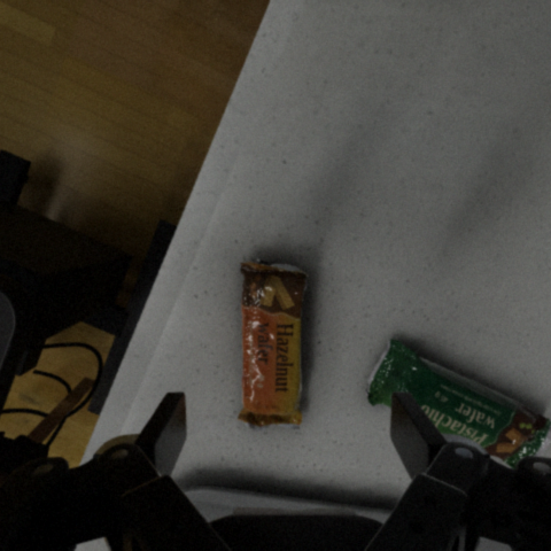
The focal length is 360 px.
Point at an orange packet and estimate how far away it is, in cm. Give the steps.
Pixel: (280, 387)
Edges: (272, 265), (272, 424)
Apparent size = 424 - 265 = 159 px
Real size ≈ 11.6 cm
Depth = focal length × real size / apparent size = 360 × 11.6 / 159 = 26.3 cm
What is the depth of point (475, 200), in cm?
25.4
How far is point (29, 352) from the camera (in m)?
0.962
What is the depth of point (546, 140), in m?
0.249
